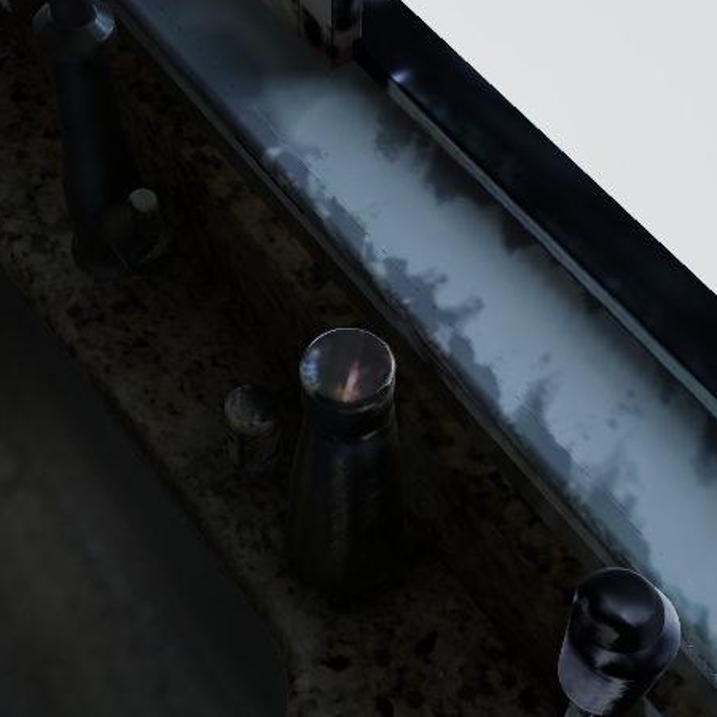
(1) Which one is closer to the lens, pixel [10, 376] or the brush at [623, 641], in this image?
(a) the brush at [623, 641] (b) pixel [10, 376]
Solution: (a)
(2) Taking pixel [644, 308] as the closer one, how much farther is pixel [244, 701]?
(a) 46.6cm (b) 28.3cm (c) 126.5cm (d) 76.8cm
Solution: (b)
(3) Need the farther of the dark grey bottle at [343, 410] and pixel [31, 654] from the camera.
(a) pixel [31, 654] (b) the dark grey bottle at [343, 410]
Solution: (a)
(4) quick check: pixel [62, 3] or pixel [85, 427] closer to cam?
(a) pixel [85, 427] (b) pixel [62, 3]
Solution: (b)
(5) Report the depth value at pixel [217, 612].
(a) 94.4cm (b) 61.9cm
Solution: (a)
(6) how far is the dark grey bottle at [343, 410] from the brush at [623, 641] in real life
(a) 23.4cm (b) 38.1cm
Solution: (a)
